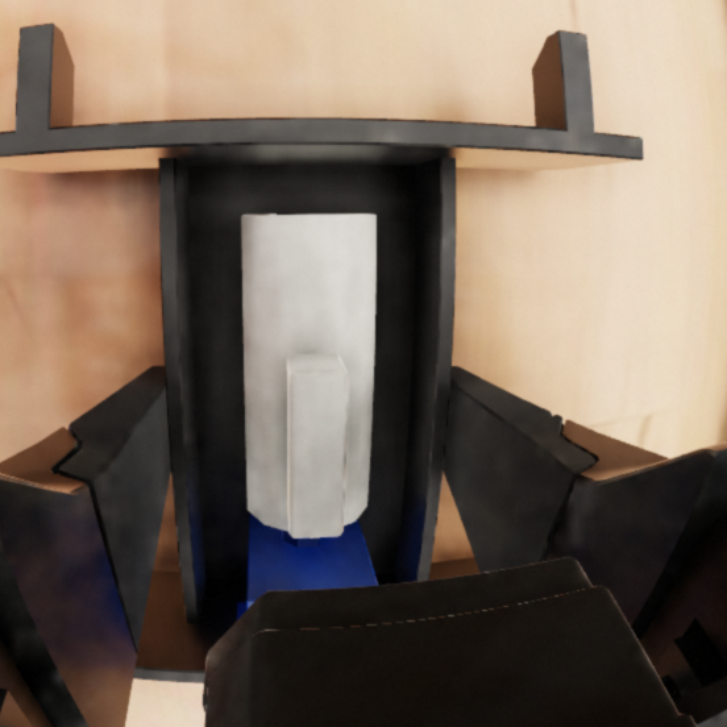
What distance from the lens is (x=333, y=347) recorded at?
9.2cm

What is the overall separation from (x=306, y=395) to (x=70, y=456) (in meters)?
0.035

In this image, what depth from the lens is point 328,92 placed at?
0.105 meters

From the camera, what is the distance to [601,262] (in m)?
0.126

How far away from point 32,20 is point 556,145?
0.110 metres

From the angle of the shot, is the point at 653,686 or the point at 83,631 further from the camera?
the point at 83,631

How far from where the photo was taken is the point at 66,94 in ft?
0.230

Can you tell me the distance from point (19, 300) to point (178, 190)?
5.0 centimetres

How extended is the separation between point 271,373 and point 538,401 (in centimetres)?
7.1

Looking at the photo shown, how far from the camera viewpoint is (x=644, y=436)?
14.3 centimetres

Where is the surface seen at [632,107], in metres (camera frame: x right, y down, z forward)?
(0.070, -0.060, 0.118)

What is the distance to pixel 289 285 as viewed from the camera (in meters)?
0.088

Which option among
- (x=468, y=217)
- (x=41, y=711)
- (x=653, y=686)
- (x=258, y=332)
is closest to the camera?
(x=653, y=686)

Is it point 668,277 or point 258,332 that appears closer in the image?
point 258,332

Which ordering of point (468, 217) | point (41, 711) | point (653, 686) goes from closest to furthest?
point (653, 686), point (41, 711), point (468, 217)

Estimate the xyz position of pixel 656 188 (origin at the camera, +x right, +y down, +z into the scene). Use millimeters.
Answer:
(77, -40, 124)

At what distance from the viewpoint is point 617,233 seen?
0.125 metres

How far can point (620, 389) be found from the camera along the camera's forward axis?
0.137 m

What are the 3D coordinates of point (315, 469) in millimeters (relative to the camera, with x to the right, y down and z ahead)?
(-7, 17, 86)

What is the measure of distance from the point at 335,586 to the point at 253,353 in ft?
0.150

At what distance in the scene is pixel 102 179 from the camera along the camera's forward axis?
0.101 meters

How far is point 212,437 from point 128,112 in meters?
0.072

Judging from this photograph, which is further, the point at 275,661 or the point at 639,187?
the point at 639,187
